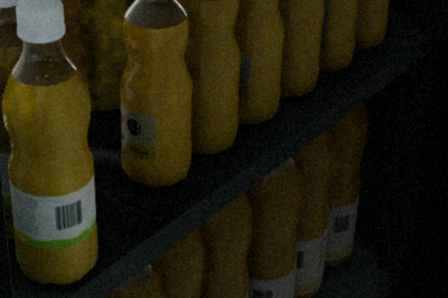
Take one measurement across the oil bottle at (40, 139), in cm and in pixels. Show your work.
Actual size ~ 5.4 cm
Endpoints: (11, 141), (86, 137)
Size in the image = sqrt((86 - 11)**2 + (141 - 137)**2) = 75 px
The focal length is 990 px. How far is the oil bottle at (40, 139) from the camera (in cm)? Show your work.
Depth = focal length * actual size / size in the image = 990 * 5.4 / 75 = 71.3 cm
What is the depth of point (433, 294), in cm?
150.7
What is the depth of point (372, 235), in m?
1.367
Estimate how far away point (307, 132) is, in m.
0.965
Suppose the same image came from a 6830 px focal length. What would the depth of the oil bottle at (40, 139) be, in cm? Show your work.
Depth = focal length * actual size / size in the image = 6830 * 5.4 / 75 = 491.8 cm
